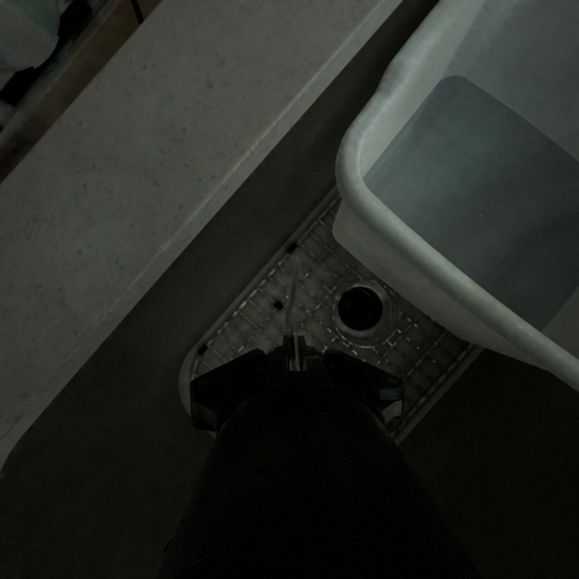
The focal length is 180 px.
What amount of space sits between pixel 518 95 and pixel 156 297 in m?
0.475

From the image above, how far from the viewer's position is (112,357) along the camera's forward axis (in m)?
0.147

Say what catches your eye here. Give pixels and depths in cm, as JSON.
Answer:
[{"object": "metal sink grid", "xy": [280, 305], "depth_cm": 32.1}]

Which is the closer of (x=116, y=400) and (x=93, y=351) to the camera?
(x=93, y=351)

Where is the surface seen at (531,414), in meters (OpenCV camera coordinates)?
(0.303, 0.157, 0.228)

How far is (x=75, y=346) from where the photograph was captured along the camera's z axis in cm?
10.7

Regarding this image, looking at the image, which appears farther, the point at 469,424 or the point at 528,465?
the point at 469,424

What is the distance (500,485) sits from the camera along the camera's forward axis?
20.9 centimetres

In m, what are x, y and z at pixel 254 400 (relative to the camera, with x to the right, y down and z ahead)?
(-0.013, 0.040, 0.066)

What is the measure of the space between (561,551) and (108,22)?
2.569 feet

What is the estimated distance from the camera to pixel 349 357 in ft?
0.456

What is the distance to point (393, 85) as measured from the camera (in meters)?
0.138

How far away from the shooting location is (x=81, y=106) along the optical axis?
0.108m

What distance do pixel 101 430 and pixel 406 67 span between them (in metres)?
0.429

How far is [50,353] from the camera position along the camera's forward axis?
107mm

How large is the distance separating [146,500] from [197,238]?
0.305 meters

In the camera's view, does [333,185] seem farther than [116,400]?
Yes

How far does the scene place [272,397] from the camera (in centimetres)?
6.3
